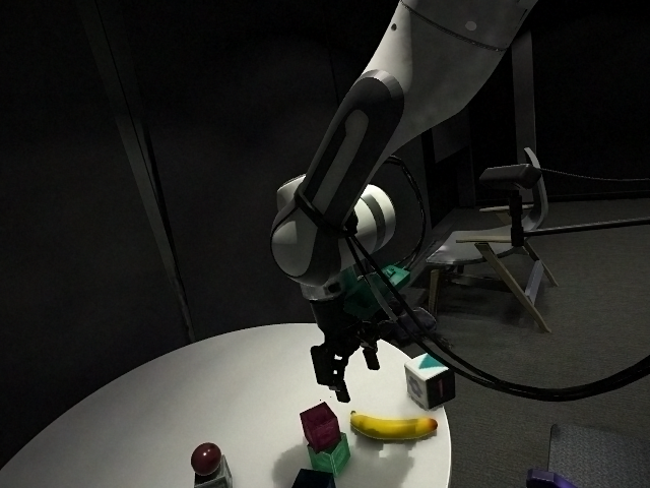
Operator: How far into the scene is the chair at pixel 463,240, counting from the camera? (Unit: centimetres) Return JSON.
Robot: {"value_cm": 241.6}
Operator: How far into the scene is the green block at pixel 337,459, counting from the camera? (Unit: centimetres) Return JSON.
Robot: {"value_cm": 72.8}
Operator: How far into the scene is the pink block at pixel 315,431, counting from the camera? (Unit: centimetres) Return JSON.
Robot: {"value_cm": 70.5}
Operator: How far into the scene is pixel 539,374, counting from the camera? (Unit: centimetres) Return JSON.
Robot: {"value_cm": 200.3}
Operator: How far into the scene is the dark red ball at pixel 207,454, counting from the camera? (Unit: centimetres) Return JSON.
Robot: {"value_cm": 69.7}
